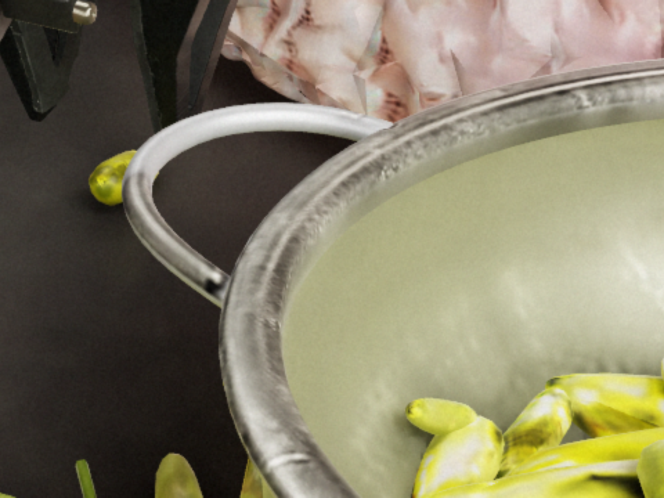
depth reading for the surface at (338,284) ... 484 mm.
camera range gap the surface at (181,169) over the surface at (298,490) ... 269 mm.
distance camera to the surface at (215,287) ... 446 mm.
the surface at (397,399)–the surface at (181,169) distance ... 171 mm.
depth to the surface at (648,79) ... 525 mm.
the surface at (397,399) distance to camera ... 497 mm.
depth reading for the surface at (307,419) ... 472 mm.
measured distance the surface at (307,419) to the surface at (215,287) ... 39 mm.
